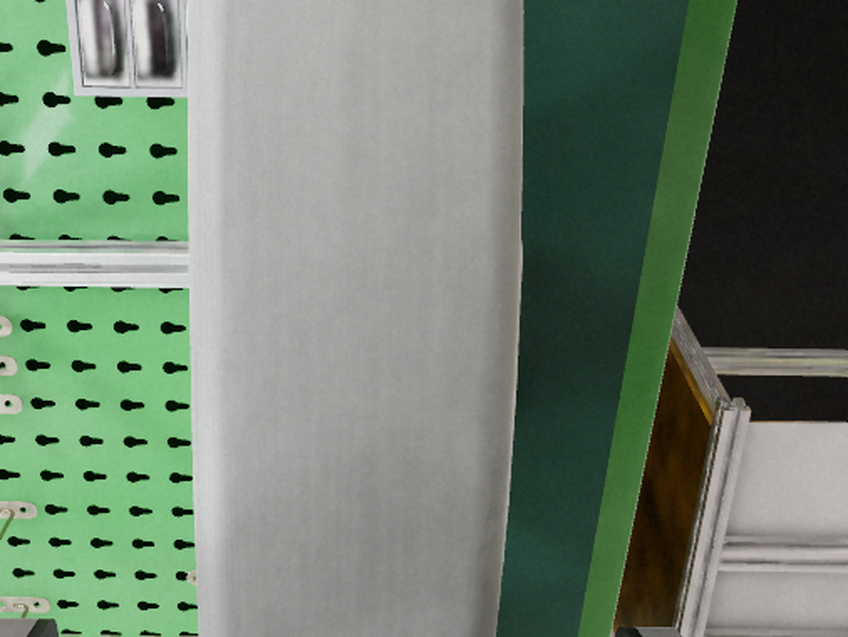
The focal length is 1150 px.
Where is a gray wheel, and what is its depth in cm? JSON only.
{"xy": [336, 503], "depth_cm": 12.5}
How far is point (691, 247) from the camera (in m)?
1.272
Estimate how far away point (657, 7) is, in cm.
18.4
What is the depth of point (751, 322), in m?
1.319
